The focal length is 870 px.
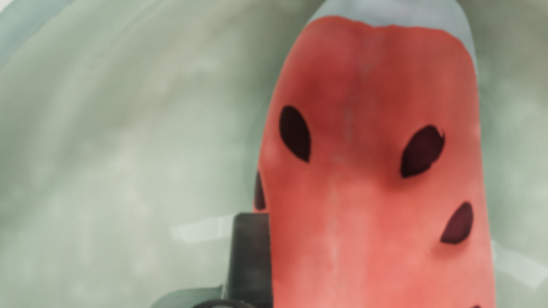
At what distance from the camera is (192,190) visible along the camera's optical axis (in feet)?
0.668

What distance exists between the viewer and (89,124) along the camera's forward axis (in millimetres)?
167

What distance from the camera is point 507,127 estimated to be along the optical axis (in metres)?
0.197

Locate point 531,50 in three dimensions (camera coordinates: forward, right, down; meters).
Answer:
(0.183, 0.053, -0.021)

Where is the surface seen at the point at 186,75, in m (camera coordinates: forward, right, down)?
(0.186, -0.019, -0.017)

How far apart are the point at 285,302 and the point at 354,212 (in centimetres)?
2.5

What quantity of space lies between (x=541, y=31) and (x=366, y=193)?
5.3 centimetres

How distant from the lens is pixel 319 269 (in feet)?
0.545

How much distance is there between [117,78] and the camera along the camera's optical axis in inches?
6.45

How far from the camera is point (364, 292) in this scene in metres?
0.164

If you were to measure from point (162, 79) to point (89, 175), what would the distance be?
0.082 ft

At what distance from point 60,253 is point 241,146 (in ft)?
0.164

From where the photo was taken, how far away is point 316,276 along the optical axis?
0.167 metres

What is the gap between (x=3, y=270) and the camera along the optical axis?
0.156 m

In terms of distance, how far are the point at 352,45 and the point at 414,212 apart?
1.33 inches

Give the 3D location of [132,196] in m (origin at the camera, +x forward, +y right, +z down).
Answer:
(0.194, -0.032, 0.009)

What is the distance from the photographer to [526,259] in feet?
0.683
